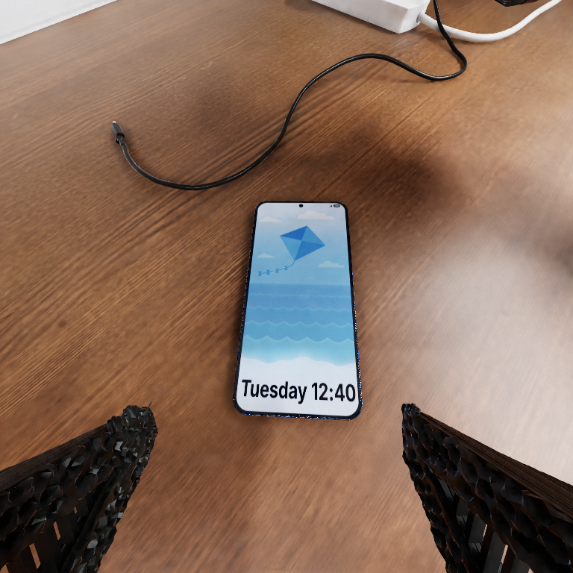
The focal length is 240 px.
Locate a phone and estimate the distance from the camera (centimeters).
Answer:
(304, 335), 15.2 centimeters

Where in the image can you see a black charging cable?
[234,176]

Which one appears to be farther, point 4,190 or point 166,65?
point 166,65

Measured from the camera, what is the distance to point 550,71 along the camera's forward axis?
0.288 m

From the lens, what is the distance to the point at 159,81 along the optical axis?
0.283 metres

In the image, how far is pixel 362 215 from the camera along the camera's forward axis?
203mm

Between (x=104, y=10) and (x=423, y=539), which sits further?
(x=104, y=10)

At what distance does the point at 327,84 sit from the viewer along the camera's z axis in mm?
279

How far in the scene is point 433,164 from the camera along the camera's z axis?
0.226 m

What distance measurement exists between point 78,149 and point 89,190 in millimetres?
61

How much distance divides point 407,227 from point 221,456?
208 millimetres

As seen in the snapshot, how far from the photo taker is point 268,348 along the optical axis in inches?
5.90

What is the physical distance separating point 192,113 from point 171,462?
31.5cm

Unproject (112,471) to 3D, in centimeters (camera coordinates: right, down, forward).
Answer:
(-5.1, 5.4, 7.0)

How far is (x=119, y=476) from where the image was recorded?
71 mm

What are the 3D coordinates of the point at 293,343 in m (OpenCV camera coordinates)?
(0.004, 0.036, 0.151)

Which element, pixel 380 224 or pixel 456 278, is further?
pixel 380 224

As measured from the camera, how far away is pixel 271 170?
224mm

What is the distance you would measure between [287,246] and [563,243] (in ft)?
0.722
